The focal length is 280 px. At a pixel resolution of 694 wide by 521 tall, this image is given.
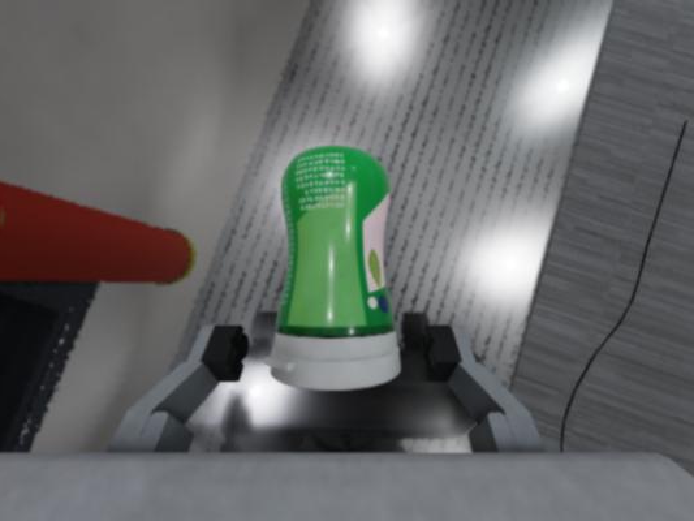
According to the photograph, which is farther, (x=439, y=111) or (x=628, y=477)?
(x=439, y=111)

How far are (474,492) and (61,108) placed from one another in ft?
0.84

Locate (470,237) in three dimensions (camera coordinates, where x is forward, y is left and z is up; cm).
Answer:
(14.5, -6.5, 1.2)

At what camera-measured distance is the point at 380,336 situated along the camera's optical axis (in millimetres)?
99

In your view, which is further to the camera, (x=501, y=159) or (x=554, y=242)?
(x=554, y=242)

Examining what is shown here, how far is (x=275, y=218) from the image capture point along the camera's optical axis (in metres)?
0.15

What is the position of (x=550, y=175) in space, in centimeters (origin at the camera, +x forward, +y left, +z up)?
(14.7, -10.9, 4.5)

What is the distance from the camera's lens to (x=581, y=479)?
69mm

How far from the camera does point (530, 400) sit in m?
0.89

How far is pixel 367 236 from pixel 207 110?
12.5 cm

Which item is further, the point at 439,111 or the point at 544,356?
the point at 544,356

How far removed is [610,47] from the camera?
98.7 cm

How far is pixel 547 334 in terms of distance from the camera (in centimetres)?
90.5

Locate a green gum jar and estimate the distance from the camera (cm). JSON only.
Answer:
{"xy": [332, 315], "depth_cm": 9.5}

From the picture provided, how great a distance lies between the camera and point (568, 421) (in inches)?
34.58

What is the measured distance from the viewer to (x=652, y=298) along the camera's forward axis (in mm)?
903

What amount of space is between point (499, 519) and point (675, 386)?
1.35m

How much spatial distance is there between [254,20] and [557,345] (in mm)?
1130
